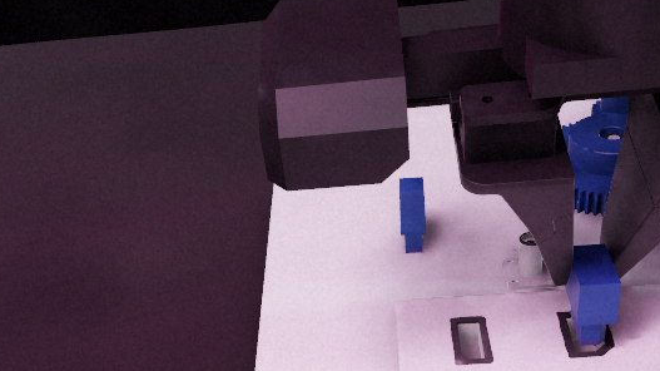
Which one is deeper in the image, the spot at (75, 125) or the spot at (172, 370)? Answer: the spot at (75, 125)
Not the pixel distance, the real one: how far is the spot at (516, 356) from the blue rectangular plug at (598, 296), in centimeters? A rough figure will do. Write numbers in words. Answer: three centimetres
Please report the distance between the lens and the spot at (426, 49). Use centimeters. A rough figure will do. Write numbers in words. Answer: twenty-eight centimetres
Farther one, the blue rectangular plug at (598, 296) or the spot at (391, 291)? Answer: the spot at (391, 291)
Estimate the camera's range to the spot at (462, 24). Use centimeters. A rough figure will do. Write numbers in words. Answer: fifty-nine centimetres
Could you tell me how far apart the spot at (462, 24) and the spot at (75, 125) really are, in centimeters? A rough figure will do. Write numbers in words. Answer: twenty-three centimetres
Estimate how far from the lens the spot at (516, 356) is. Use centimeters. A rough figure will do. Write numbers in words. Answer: thirty-three centimetres
